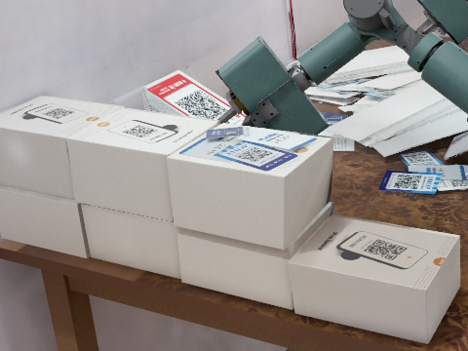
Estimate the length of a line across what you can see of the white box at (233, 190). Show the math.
True size ≈ 19.9 cm
Edges: (169, 190), (331, 190)
Size in the image = 331 - 169 = 162 px
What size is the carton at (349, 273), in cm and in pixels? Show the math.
True size ≈ 20.3 cm
Edges: (288, 263), (457, 292)
Size in the image = √((457 - 288)² + (292 - 263)²) = 171 px
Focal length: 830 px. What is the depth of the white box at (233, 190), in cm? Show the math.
Depth = focal length × true size / size in the image = 830 × 19.9 / 162 = 102.0 cm
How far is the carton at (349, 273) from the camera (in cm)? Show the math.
Depth = focal length × true size / size in the image = 830 × 20.3 / 171 = 98.5 cm
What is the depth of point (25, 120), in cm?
114.2
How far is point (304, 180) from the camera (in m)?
0.954
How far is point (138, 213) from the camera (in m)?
1.052
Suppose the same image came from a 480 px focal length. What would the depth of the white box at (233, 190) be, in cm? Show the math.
Depth = focal length × true size / size in the image = 480 × 19.9 / 162 = 59.0 cm
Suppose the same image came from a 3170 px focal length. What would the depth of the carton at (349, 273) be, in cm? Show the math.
Depth = focal length × true size / size in the image = 3170 × 20.3 / 171 = 376.3 cm
